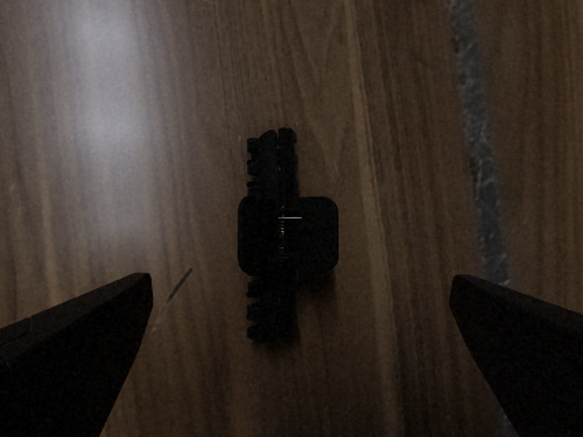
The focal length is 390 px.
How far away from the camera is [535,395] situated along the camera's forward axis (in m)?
0.080

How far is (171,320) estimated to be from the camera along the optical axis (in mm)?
204

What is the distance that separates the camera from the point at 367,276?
0.755ft

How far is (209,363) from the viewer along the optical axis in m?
0.208

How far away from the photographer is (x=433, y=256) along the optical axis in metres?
0.240

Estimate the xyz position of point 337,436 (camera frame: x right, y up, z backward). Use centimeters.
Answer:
(2.7, -12.6, -22.3)

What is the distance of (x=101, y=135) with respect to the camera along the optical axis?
0.199 m

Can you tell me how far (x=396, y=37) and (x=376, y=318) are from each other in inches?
6.76

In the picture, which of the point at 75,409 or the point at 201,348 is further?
the point at 201,348

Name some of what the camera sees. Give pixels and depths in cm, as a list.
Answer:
- black hair clip [272, 236]: 17.7 cm

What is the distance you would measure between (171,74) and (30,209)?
10.1 cm

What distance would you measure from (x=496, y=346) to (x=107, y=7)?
0.231 m

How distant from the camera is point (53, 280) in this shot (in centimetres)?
19.2

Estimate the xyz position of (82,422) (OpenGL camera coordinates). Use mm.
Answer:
(-41, -40, -75)

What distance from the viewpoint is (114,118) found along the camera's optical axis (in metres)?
0.201

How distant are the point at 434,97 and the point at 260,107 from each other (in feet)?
0.365

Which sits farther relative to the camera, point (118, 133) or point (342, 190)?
point (342, 190)

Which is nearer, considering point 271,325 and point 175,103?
point 271,325
